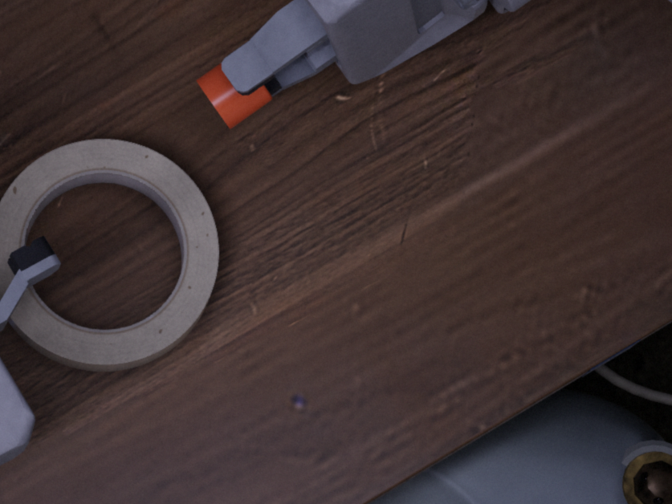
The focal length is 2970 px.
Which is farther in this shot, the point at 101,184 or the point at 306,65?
the point at 101,184

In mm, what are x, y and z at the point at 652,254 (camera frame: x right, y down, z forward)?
(162, 1, 1521)

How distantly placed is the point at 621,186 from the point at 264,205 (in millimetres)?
184

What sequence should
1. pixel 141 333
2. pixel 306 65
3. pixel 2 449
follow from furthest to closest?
pixel 141 333 > pixel 306 65 > pixel 2 449

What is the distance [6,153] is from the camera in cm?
149.7

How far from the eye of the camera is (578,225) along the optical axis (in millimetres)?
1520

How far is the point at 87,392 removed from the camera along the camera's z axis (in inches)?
58.18

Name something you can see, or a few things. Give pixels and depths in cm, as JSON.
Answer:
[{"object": "tape roll", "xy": [190, 203], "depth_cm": 147.7}]

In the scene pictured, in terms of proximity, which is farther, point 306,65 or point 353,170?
point 353,170

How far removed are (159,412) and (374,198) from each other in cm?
15.6

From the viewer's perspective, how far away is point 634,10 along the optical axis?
1.545 m

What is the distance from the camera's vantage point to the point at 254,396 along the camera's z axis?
4.875ft

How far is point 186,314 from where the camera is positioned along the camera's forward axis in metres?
1.466

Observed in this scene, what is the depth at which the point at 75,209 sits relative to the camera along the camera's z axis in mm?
1495

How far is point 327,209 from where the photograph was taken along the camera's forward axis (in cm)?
150.8

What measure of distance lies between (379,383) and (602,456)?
0.538 metres

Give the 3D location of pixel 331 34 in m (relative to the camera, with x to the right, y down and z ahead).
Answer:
(-0.002, -0.093, 1.273)

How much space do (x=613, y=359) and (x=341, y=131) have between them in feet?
2.986
